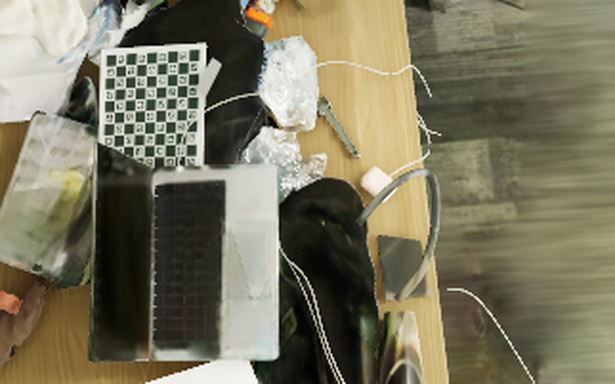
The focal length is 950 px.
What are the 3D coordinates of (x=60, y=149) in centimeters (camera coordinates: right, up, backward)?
(-46.2, 7.9, -175.1)

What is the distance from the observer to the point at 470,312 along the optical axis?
7.994ft

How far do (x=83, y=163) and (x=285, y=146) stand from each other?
37.7 centimetres

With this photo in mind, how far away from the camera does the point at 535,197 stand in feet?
8.147

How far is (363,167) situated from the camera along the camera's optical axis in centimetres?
180.3

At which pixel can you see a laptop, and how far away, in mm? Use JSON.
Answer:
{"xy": [220, 255], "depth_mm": 1662}

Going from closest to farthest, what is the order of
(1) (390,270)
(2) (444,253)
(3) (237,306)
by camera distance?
(3) (237,306), (1) (390,270), (2) (444,253)

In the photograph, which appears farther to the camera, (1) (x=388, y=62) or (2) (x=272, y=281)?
(1) (x=388, y=62)

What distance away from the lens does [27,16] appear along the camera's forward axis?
1834 mm

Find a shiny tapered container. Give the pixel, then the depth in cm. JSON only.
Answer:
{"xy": [402, 365], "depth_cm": 165.9}

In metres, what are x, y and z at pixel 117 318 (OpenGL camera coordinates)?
(-0.307, -0.204, -1.519)

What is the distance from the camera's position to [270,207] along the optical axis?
5.486 feet

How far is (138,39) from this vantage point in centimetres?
175.2

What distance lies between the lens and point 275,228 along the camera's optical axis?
1.665 metres

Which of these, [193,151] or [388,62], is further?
[388,62]

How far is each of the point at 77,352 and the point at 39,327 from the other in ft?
0.292

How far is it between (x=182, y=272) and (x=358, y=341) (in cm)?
33.2

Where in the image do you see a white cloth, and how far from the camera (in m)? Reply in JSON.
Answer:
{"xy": [29, 8], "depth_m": 1.845}

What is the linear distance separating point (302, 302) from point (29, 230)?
0.523 meters

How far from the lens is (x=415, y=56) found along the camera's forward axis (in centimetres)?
256.7
